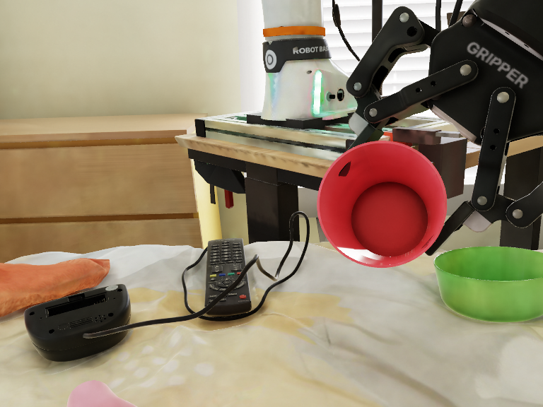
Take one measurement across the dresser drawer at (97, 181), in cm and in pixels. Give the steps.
Actual size ~ 21.1 cm
Opposite edges: (96, 146), (99, 215)
Size in pixels = sqrt((99 - 96)**2 + (215 - 146)**2) = 69 px
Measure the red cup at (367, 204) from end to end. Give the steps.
Actual size ~ 7.6 cm
Opposite edges: (316, 204), (446, 204)
Size in pixels = 446 - 316 = 130 px
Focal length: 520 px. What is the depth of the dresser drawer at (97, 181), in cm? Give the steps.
Distance = focal length * actual size / size in pixels = 520 * 21.1 / 69 = 159.0 cm
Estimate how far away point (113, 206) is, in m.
1.58
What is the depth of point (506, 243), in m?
1.69
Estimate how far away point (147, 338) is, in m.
0.53
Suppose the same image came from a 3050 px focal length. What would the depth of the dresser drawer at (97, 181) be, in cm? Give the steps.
Distance = focal length * actual size / size in pixels = 3050 * 21.1 / 69 = 932.7 cm
